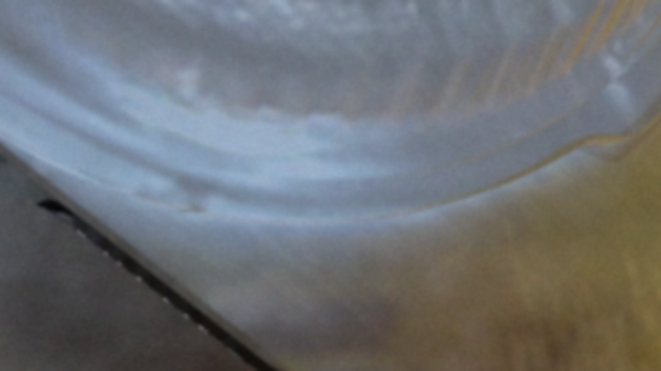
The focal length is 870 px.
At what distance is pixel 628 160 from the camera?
0.722 feet

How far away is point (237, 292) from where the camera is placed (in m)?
0.208

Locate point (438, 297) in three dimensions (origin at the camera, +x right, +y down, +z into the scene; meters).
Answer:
(0.027, 0.027, 0.212)

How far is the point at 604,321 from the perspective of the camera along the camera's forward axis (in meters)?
0.215

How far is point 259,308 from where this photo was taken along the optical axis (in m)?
0.208

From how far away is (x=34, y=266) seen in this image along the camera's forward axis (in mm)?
621

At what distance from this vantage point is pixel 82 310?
24.45 inches

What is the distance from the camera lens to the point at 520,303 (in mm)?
214

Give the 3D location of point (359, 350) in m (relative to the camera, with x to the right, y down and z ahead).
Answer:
(0.007, 0.040, 0.209)

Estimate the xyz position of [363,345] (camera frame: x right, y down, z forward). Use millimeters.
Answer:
(8, 39, 209)

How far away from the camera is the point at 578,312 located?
21.5 cm

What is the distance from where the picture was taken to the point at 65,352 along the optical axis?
24.30 inches
